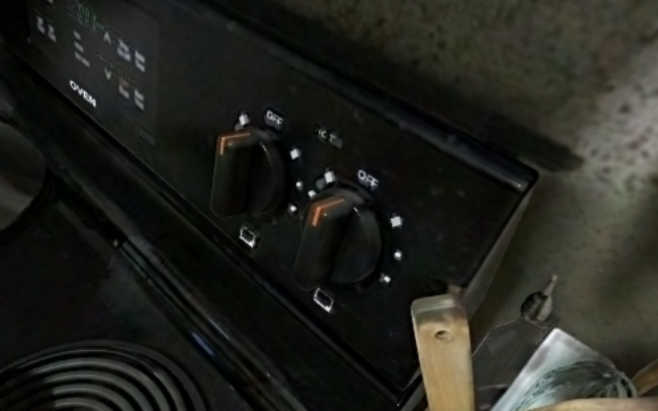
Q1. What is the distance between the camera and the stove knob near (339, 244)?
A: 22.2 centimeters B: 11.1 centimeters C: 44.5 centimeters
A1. A

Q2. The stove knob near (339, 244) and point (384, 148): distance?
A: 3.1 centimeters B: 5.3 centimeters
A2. B

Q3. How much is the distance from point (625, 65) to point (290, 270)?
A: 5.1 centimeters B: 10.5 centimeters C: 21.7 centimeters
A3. C

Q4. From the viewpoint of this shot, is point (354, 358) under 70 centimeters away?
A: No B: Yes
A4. B

